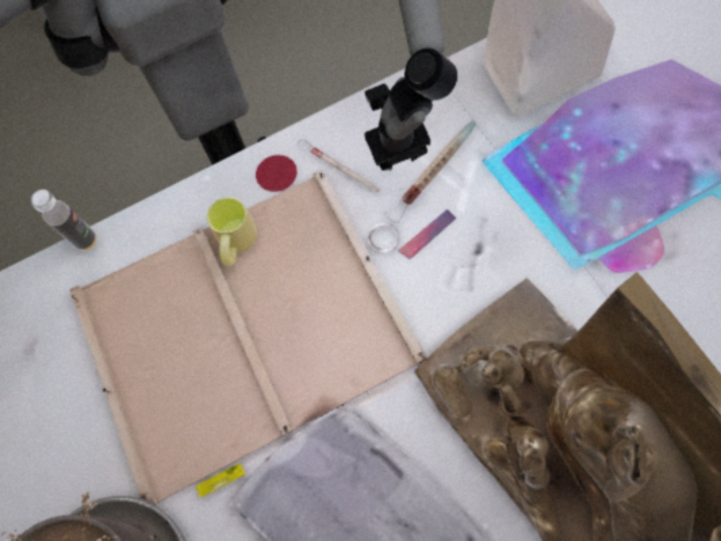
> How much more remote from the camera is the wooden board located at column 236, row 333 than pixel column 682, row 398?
0.40 m.
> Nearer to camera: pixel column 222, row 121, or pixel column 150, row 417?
Pixel column 150, row 417.
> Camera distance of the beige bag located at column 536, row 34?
1.18 m.
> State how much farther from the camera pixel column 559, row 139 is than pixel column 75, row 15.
0.29 m.
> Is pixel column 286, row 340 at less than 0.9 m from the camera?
No.
